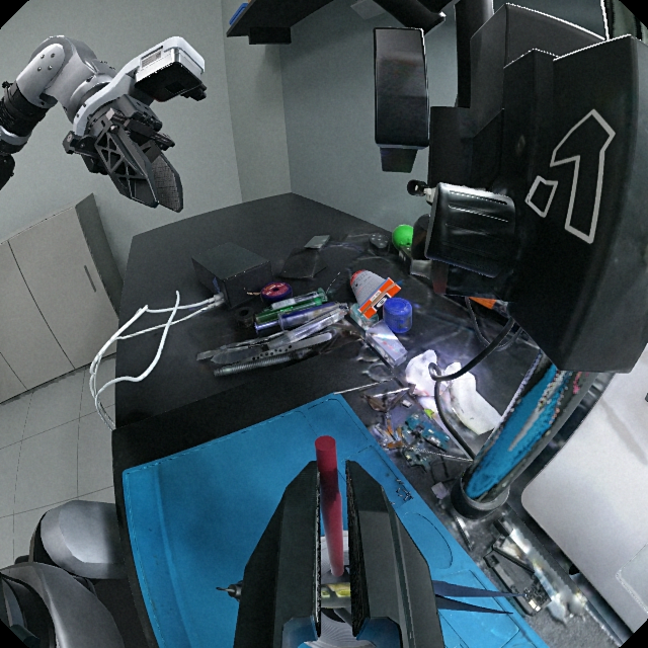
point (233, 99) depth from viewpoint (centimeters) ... 131.0
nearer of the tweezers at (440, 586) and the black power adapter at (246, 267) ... tweezers
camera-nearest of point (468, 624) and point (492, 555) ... point (468, 624)
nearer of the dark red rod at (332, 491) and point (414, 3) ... dark red rod at (332, 491)
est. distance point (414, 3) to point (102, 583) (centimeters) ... 83.9
